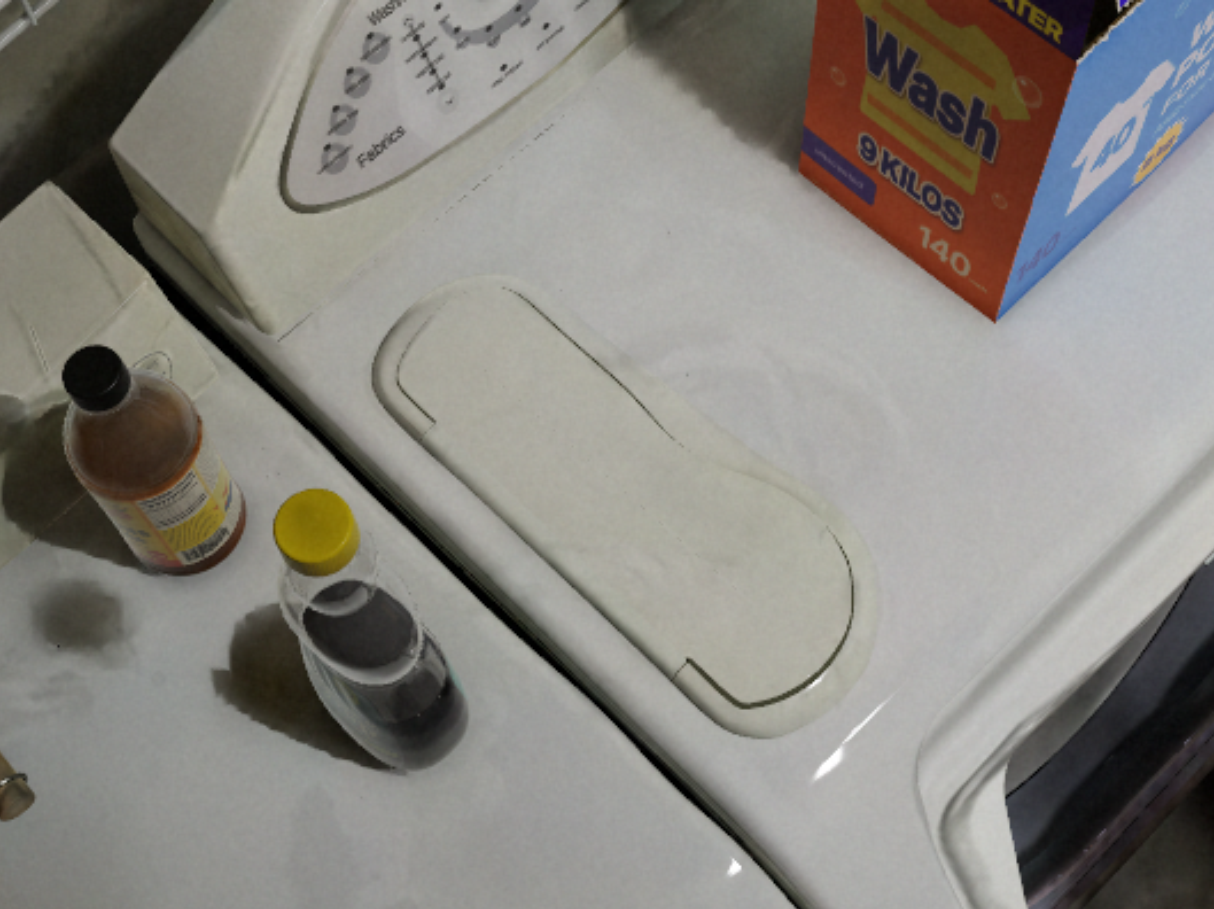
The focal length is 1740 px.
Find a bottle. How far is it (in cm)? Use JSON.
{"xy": [377, 671], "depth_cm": 79.3}
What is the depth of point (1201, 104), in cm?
101.1
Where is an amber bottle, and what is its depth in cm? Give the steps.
Pixel: (166, 444)
Endpoints: (103, 508), (213, 443)
Span in pixels = sqrt((213 - 103)**2 + (508 - 443)**2) = 128 px
True span ~ 6.5 cm
Depth = focal length * true span / span in pixels = 1740 * 6.5 / 128 = 88.4 cm
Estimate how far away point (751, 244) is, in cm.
103.6
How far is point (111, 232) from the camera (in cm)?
148.4
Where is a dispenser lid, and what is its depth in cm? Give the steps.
Pixel: (749, 609)
Endpoints: (406, 349), (828, 659)
Span in pixels = sqrt((828 - 406)**2 + (659 - 349)**2) = 524 px
True span ~ 30.0 cm
Depth = focal length * true span / span in pixels = 1740 * 30.0 / 524 = 99.6 cm
